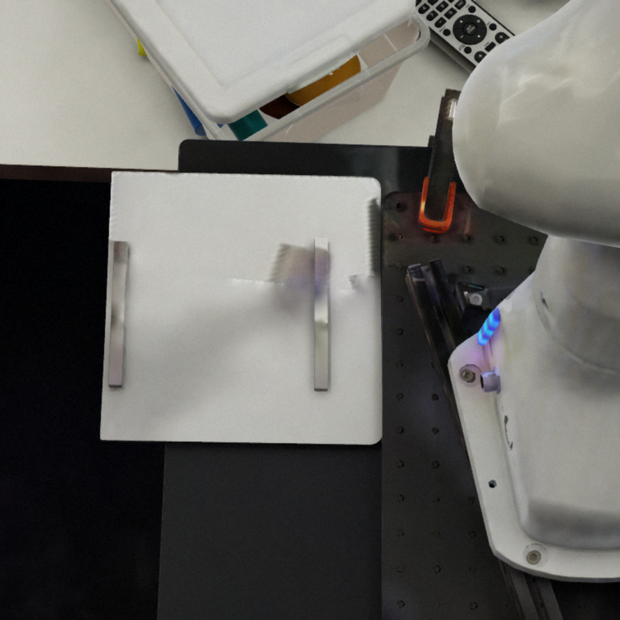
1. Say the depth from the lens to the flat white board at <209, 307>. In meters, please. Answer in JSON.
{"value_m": 1.38}
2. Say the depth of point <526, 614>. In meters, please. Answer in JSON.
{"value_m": 1.27}
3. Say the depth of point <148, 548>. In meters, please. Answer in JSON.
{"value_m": 2.23}
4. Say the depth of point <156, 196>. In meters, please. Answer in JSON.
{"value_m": 1.41}
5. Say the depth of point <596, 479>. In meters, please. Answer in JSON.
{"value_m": 1.22}
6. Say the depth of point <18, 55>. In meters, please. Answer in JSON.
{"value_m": 1.62}
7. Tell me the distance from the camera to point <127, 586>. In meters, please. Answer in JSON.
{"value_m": 2.21}
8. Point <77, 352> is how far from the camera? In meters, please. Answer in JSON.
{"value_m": 2.32}
